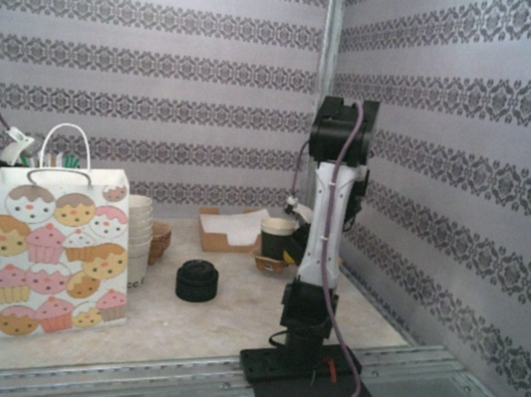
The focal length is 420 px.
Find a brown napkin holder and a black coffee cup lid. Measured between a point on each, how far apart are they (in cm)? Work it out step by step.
Brown napkin holder: at (210, 239), depth ≈ 110.9 cm
Black coffee cup lid: at (185, 275), depth ≈ 86.9 cm
Offset in the image plane ≈ 5.7 cm
Depth offset = 110.9 - 86.9 = 24.0 cm
Distance = sqrt(offset in the image plane^2 + depth offset^2) = sqrt(5.7^2 + 24.0^2) = 24.7 cm
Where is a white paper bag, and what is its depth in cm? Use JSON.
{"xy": [82, 231], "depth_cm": 69.0}
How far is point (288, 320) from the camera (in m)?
0.678
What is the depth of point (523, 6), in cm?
67.2
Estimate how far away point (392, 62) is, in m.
1.037
